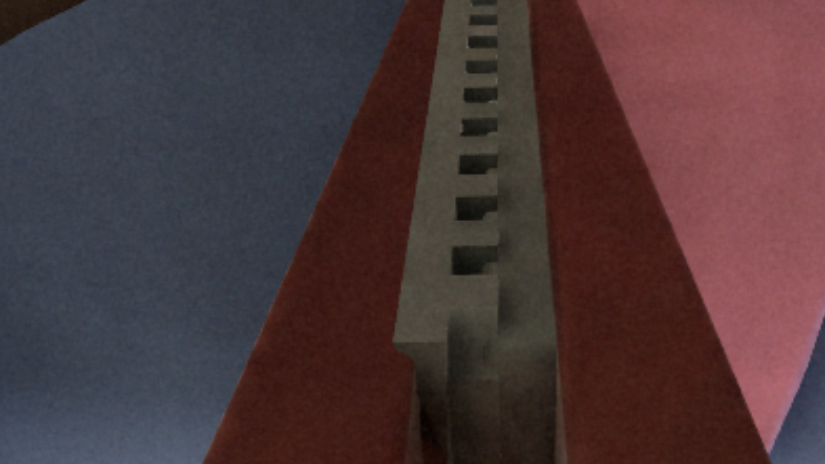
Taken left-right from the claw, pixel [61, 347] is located 6.9 centimeters left.
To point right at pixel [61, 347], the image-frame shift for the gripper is down.
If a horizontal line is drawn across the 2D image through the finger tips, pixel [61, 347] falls below it.
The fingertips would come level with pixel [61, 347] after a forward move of 3.8 centimeters.
